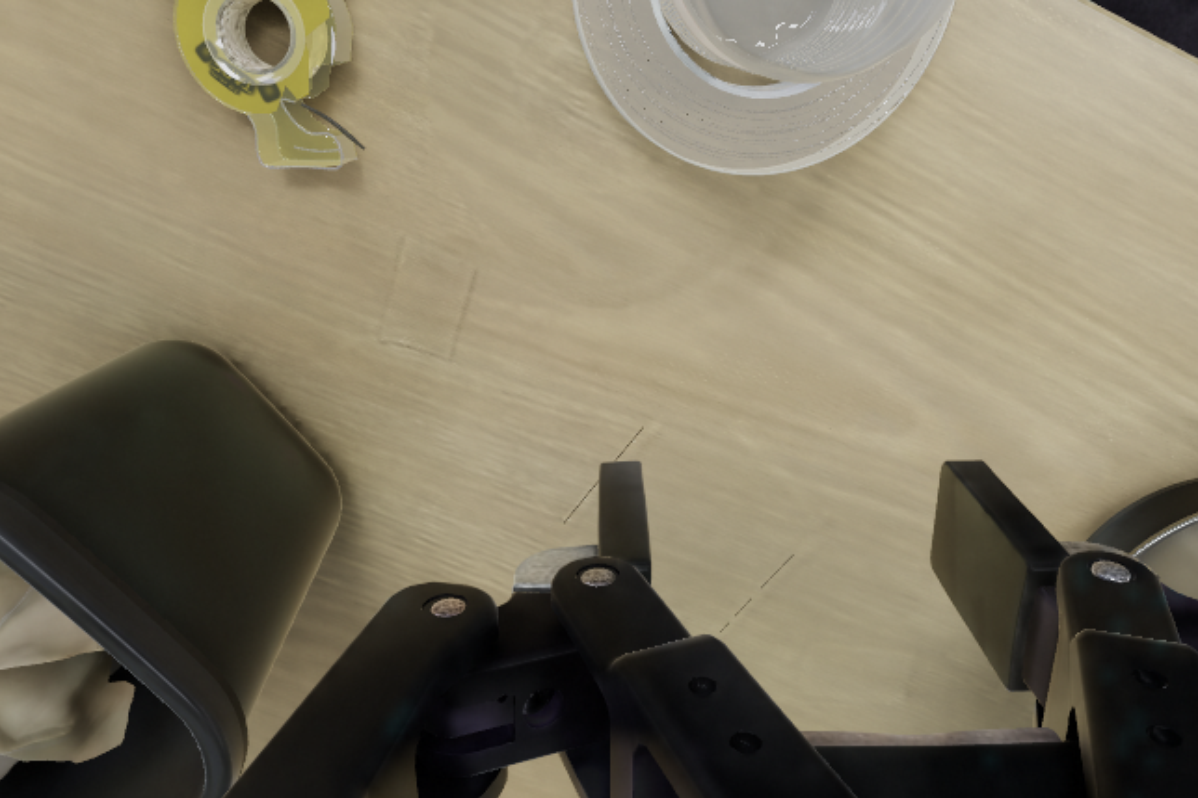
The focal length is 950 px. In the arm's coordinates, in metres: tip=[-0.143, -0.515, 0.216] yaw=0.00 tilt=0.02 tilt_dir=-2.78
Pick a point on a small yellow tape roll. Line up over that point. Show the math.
Small yellow tape roll: pixel (298, 134)
Going straight down, the gripper lands at: (702, 255)
Gap right in the image ≈ -0.142 m
Gap up in the image ≈ 0.047 m
Image right, in the arm's axes = (cos(yaw), sin(yaw)) = (cos(0.00), sin(0.00)) = (1.000, 0.000)
Image up, in the arm's axes = (-sin(yaw), cos(yaw)) = (0.000, 1.000)
Move = gap right × image right + gap up × image up = -0.142 × (1.000, 0.000) + 0.047 × (0.000, 1.000) = (-0.142, 0.047) m
Goal = tip + move = (-0.143, -0.515) + (-0.142, 0.047) = (-0.285, -0.468) m
Distance to move = √((-0.142)² + 0.047²) = 0.150 m
Lined up before the move (within 0.02 m)? 0.150 ≥ 0.02, so no
